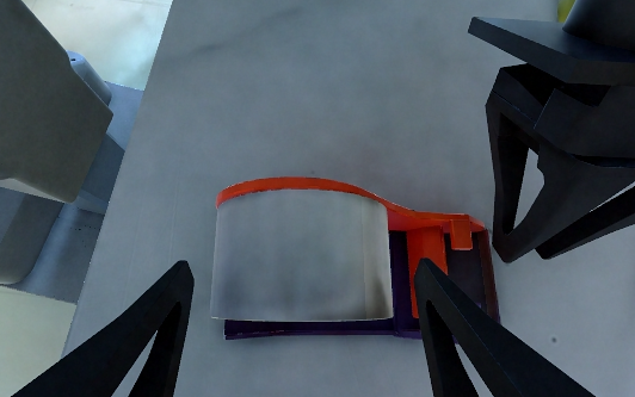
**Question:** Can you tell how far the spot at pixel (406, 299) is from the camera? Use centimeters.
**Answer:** 20.3 cm

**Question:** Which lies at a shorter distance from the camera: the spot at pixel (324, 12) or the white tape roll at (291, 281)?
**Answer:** the white tape roll at (291, 281)

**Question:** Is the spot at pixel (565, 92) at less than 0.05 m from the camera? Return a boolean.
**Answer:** false

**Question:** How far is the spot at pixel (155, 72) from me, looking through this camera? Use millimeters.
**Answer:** 242 mm

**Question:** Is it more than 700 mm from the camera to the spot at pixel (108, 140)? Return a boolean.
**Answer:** false

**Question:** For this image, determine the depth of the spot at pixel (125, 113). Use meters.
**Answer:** 0.771 m

